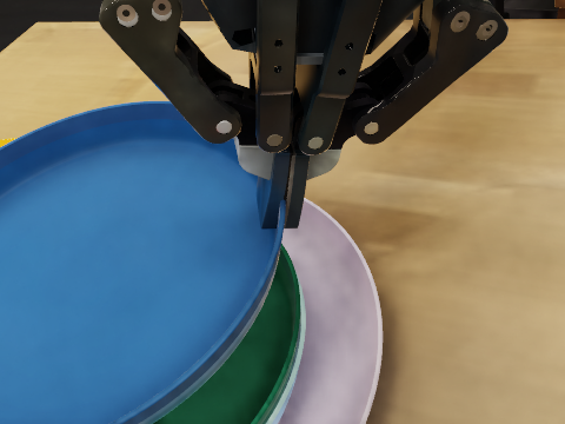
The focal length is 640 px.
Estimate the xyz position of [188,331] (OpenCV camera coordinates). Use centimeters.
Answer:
(-3.4, 4.4, 23.4)

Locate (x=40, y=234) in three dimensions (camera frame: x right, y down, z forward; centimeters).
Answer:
(-11.1, 1.1, 29.2)

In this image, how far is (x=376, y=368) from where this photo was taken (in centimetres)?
26.8

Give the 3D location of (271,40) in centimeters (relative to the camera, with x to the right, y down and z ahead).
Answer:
(-0.3, -5.1, 19.3)

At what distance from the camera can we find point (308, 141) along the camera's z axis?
224mm

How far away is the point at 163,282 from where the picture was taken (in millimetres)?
254

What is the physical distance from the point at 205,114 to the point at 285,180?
1.69 inches

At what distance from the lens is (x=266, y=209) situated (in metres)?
0.24

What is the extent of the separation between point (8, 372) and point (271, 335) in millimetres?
116

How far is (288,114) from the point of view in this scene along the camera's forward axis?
0.22 m

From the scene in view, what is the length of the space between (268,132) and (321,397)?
12.8 centimetres

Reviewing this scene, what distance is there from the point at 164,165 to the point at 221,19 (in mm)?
125

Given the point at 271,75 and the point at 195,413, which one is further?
the point at 195,413

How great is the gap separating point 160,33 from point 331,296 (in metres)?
0.18

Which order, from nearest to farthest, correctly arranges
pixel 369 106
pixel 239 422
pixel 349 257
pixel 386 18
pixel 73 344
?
pixel 386 18, pixel 369 106, pixel 73 344, pixel 239 422, pixel 349 257

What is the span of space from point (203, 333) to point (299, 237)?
133mm

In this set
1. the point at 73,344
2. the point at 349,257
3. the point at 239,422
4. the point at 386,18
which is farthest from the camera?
the point at 349,257

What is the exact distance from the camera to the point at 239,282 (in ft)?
0.81

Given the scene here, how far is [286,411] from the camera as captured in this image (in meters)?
0.28

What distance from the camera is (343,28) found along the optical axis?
0.19m

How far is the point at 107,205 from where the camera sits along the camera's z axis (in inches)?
11.66

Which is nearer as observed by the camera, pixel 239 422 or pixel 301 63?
pixel 301 63

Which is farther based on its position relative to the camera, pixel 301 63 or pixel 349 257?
pixel 349 257
